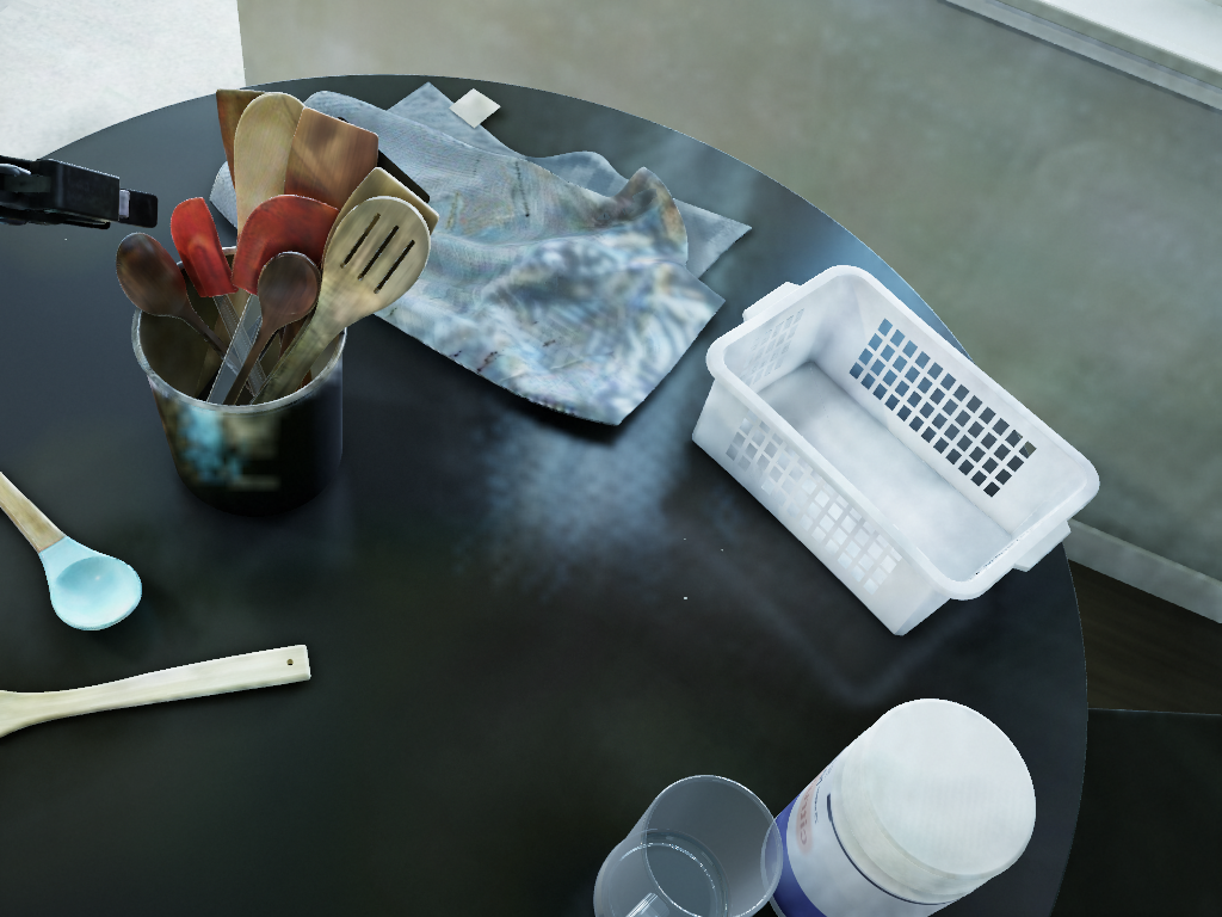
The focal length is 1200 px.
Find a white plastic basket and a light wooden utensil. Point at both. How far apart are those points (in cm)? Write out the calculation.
White plastic basket: pixel (831, 469), depth ≈ 91.5 cm
Light wooden utensil: pixel (56, 707), depth ≈ 82.4 cm
Gap across the image ≈ 57.1 cm
Depth gap = 91.5 − 82.4 = 9.1 cm
Straight-line distance = √(gap across the image² + depth gap²) = √(57.1² + 9.1²) = 57.8 cm
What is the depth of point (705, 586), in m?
0.971
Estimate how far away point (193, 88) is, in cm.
220.3
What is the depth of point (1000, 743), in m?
0.711
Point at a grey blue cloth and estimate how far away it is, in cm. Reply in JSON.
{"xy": [604, 303], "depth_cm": 109.4}
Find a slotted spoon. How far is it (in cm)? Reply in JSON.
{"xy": [334, 301], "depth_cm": 82.4}
